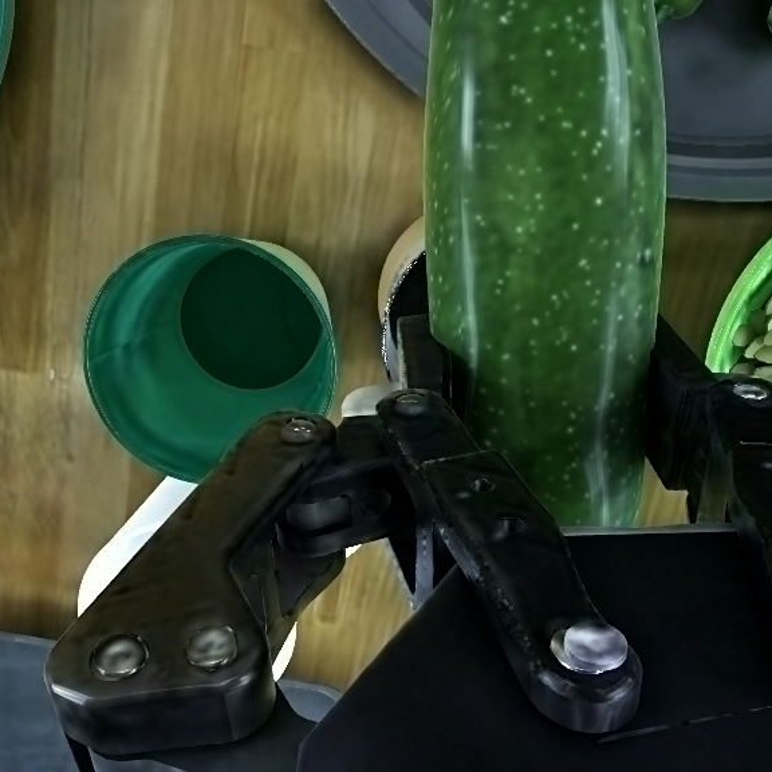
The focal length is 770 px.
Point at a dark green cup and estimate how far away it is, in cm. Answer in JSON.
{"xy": [192, 346], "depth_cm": 29.9}
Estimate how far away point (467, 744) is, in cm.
7.3
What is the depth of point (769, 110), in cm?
27.2
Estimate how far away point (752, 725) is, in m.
0.074
